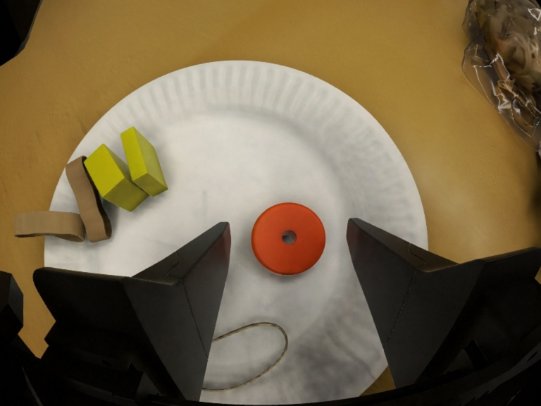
The span of the small orange toy from edge to edge is 3.7 cm.
The distance from the yellow block seen at x=145, y=161 to the rubber band seen at x=258, y=376 is 12.5 cm.
The depth at the wide rubber band seen at x=86, y=209 is 12.2 cm.
